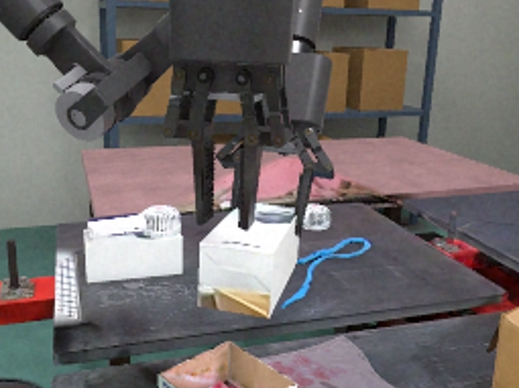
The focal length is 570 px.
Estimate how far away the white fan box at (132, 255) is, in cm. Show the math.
Physical span ≈ 14.3 cm
Opposite edges: (85, 255), (182, 255)
Span in the image = 182 − 85 = 97 px
Distance = focal length × physical span ÷ span in the image = 570 × 14.3 ÷ 97 = 84.0 cm
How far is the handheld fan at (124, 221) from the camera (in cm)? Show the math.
Physical span ≈ 13.8 cm
Opposite edges: (88, 221), (181, 221)
Span in the image = 181 − 88 = 93 px
Distance = focal length × physical span ÷ span in the image = 570 × 13.8 ÷ 93 = 84.6 cm
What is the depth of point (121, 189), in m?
1.61
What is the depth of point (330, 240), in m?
1.03
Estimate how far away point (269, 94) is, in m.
0.40
